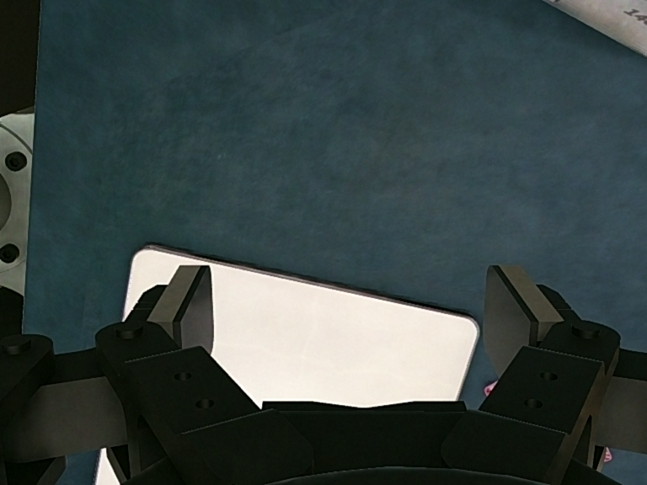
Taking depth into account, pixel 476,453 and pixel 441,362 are 390 mm apart.
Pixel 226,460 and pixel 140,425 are 33 mm apart.
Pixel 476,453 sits 84 mm from the camera.
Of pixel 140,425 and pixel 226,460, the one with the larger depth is pixel 140,425.
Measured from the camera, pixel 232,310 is 457 mm away.
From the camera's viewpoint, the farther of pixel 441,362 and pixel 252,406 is pixel 441,362.
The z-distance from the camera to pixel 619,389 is 129 mm.
